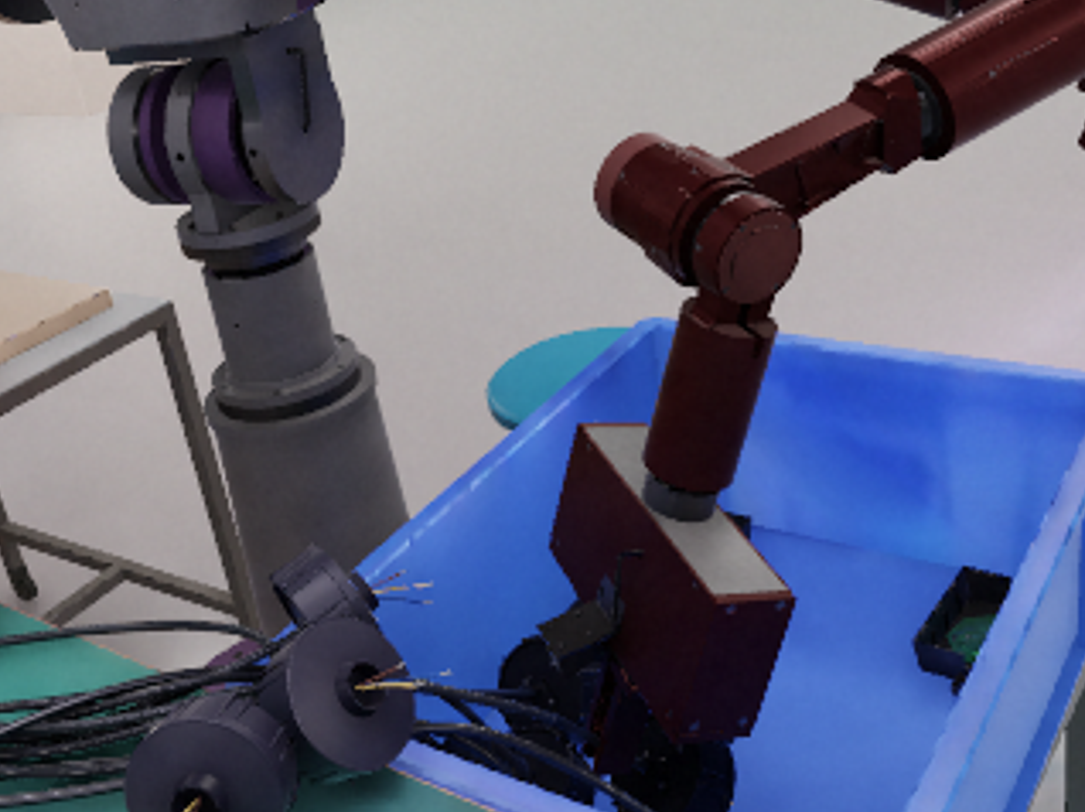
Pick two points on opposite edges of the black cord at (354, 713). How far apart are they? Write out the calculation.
True size ≈ 7.3 cm
Edge pixels: (270, 662), (405, 744)
Apparent size = √((405 − 270)² + (744 − 662)²) = 158 px
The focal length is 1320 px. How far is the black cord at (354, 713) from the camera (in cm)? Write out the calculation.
Depth = focal length × true size / apparent size = 1320 × 7.3 / 158 = 61.0 cm
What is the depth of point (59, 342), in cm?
165.7
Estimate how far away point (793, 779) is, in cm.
79.2
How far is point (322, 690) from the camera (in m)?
0.589
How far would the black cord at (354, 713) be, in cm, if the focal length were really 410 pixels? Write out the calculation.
Depth = focal length × true size / apparent size = 410 × 7.3 / 158 = 18.9 cm
